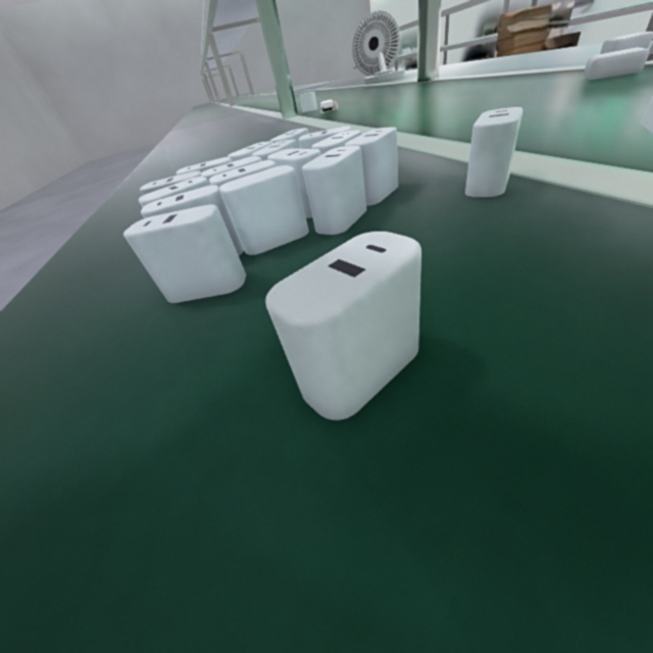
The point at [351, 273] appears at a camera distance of 0.08 m.
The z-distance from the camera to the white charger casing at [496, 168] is 0.18 m.
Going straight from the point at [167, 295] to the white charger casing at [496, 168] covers 0.21 m.
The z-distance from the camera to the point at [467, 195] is 0.20 m.
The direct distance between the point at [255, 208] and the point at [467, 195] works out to 0.14 m.
